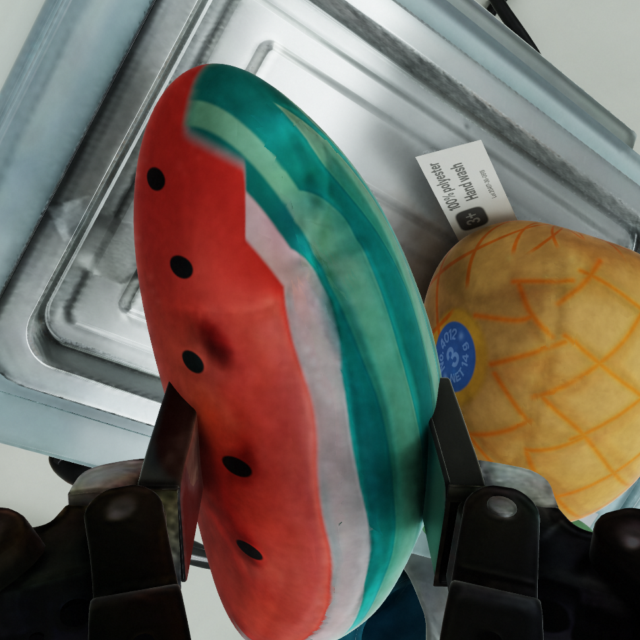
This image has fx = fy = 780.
spatial distance the black cord at [499, 2] to the point at [449, 505]: 0.379 m.
farthest of the black cord at [499, 2] and the point at [421, 412]: The black cord at [499, 2].
the plush watermelon slice at [296, 384] distance to camera: 0.135 m.
the point at [124, 294] depth: 0.236 m.
distance from camera to the point at [161, 172]: 0.141 m.
sensor-to-point at [548, 78] distance: 0.283 m.
true distance the plush watermelon slice at [296, 384] to the point at [124, 294]: 0.117 m.
